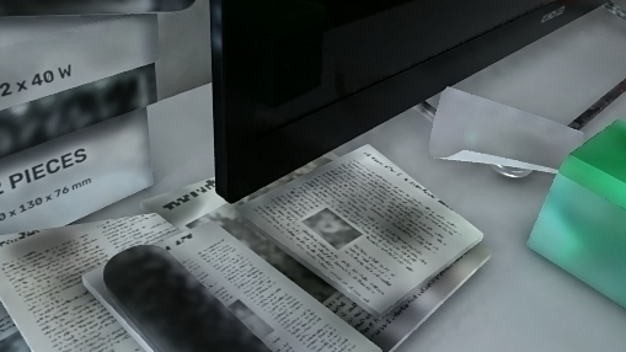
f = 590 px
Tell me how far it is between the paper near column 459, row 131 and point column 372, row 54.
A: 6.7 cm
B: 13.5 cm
B
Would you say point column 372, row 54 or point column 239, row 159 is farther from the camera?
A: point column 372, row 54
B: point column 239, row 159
A
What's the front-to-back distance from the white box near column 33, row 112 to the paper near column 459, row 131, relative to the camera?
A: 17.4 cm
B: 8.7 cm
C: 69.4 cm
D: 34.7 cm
A
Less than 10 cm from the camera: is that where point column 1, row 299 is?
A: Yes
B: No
B
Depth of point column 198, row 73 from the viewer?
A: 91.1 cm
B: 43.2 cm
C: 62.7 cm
C
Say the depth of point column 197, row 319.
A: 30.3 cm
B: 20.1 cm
A
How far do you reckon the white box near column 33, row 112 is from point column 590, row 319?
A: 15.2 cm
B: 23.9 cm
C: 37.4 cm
C
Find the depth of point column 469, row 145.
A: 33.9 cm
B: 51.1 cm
B
